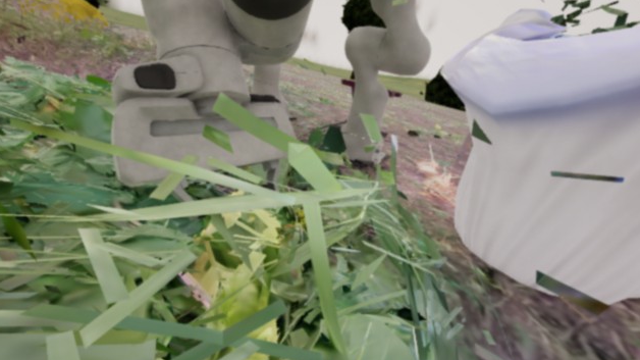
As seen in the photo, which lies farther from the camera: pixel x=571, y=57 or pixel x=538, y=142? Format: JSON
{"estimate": "pixel x=538, y=142"}
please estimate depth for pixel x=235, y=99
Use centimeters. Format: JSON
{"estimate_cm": 26.7}
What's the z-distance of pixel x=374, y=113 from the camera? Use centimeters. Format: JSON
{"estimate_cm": 72.6}
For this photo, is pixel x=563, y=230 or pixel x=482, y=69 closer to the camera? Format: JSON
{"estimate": "pixel x=482, y=69"}
